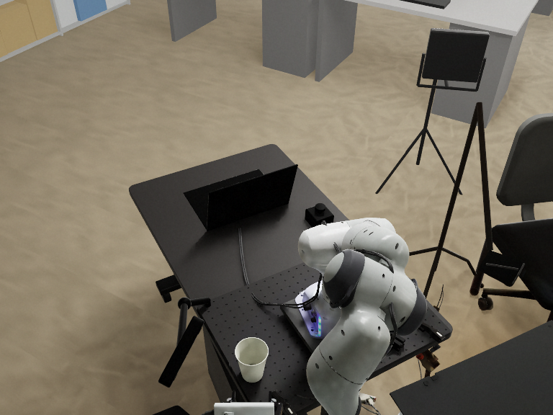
From the camera's point of view, is the laptop at (239, 202) or the paper cup at (251, 369) farther away? Answer: the laptop
If you measured straight from the laptop at (239, 202) to the paper cup at (251, 369) with a ruler, what would you get? [metres] Answer: 0.66 metres
I'd like to know the distance between the spot at (229, 310) and the spot at (183, 181). [metres] Answer: 0.70 metres
Tell which is farther away: the spot at (484, 373) or the spot at (185, 277). Answer: the spot at (185, 277)
closer one? the spot at (346, 377) / the spot at (272, 351) Answer: the spot at (346, 377)
Does the spot at (183, 181) sit beyond the 1 metre mark from the camera? Write 1 for yes and 0 for no. Answer: 1
Order the spot at (229, 310) and the spot at (220, 385) by distance to the camera: which is closest? Answer: the spot at (229, 310)
What's the as-the-crow-flies distance from the spot at (272, 351) to the spot at (484, 373)? [metres] Answer: 0.61 metres
